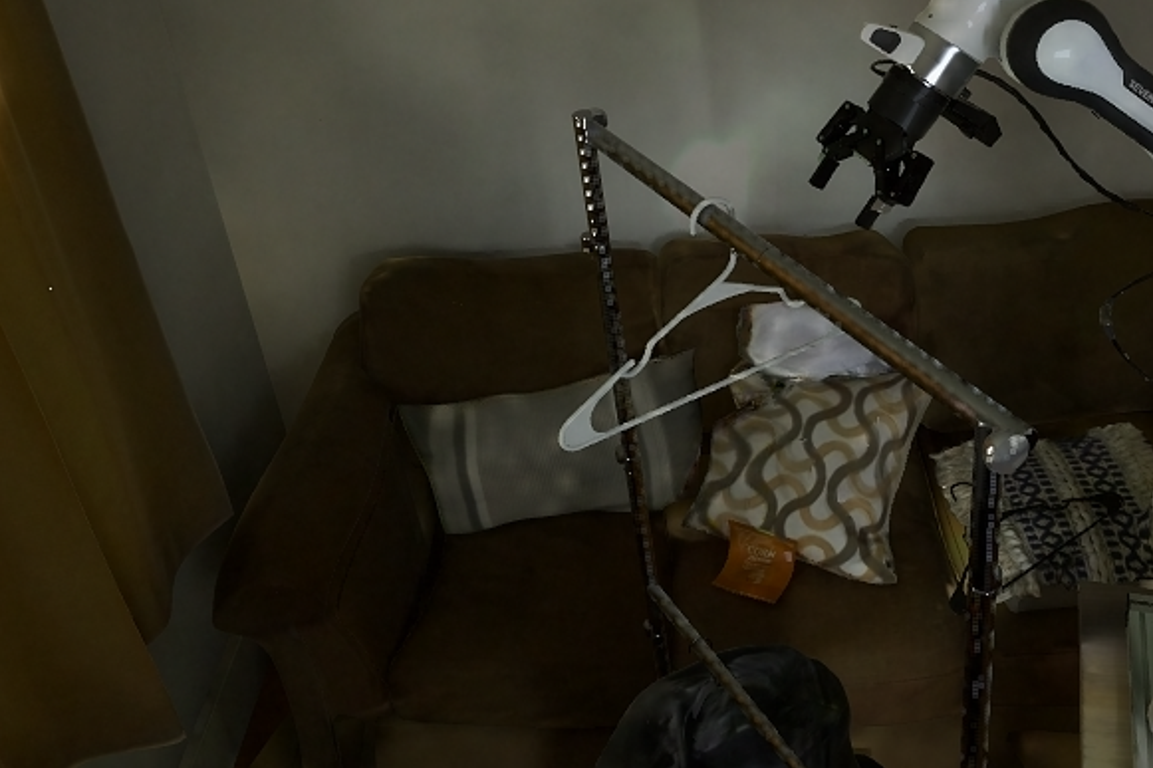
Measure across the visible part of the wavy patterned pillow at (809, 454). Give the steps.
Physical size ≈ 39.7 cm
Edge pixels: (712, 424), (898, 483)
Size in the image = √((898 − 712)² + (483 − 424)²) = 195 px
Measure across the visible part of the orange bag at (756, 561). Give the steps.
Physical size ≈ 13.2 cm
Edge pixels: (747, 595), (765, 530)
Size in the image = √((765 − 747)² + (595 − 530)²) = 67 px
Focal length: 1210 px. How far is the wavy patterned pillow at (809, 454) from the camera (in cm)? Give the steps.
Depth = focal length × physical size / size in the image = 1210 × 39.7 / 195 = 246.3 cm
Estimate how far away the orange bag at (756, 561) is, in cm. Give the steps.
Depth = focal length × physical size / size in the image = 1210 × 13.2 / 67 = 238.4 cm
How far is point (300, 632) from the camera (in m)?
2.245
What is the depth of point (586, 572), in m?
2.464
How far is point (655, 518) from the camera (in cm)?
258.9
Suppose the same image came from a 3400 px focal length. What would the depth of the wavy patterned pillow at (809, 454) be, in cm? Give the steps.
Depth = focal length × physical size / size in the image = 3400 × 39.7 / 195 = 692.2 cm
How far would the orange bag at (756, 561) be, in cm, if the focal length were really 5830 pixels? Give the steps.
Depth = focal length × physical size / size in the image = 5830 × 13.2 / 67 = 1148.6 cm
